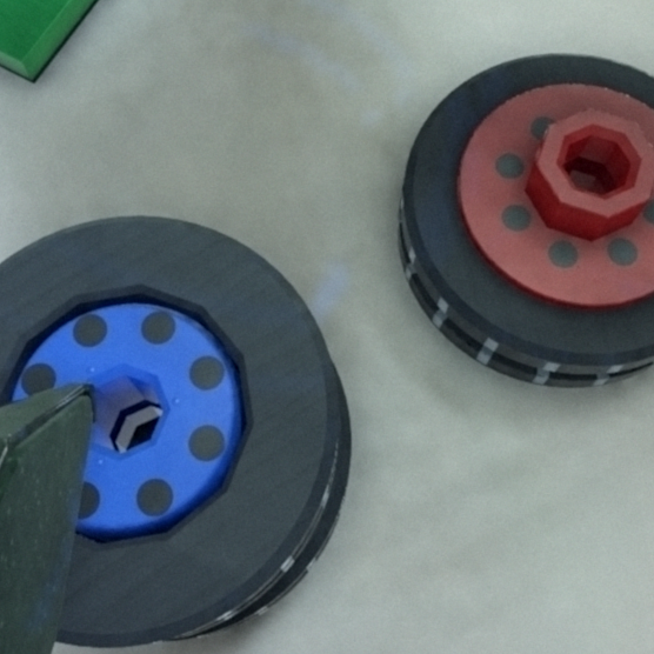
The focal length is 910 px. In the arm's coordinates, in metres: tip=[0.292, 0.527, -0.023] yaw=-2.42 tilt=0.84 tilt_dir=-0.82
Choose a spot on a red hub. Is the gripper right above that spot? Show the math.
Red hub: at (628, 181)
Where the gripper would land: (372, 474)
Offset right in the image ≈ 0.049 m
Offset up in the image ≈ 0.048 m
Image right, in the arm's axes = (cos(yaw), sin(yaw)) = (cos(-2.42), sin(-2.42)) = (-0.751, -0.661)
Image up, in the arm's axes = (-sin(yaw), cos(yaw)) = (0.661, -0.751)
Move = offset right × image right + offset up × image up = 0.049 × (-0.751, -0.661) + 0.048 × (0.661, -0.751) = (-0.005, -0.068) m
New position = tip + move = (0.292, 0.527) + (-0.005, -0.068) = (0.287, 0.459) m
Distance to move = √((-0.005)² + (-0.068)²) = 0.068 m
Lined up (within 0.02 m)? 0.068 ≥ 0.02, so no
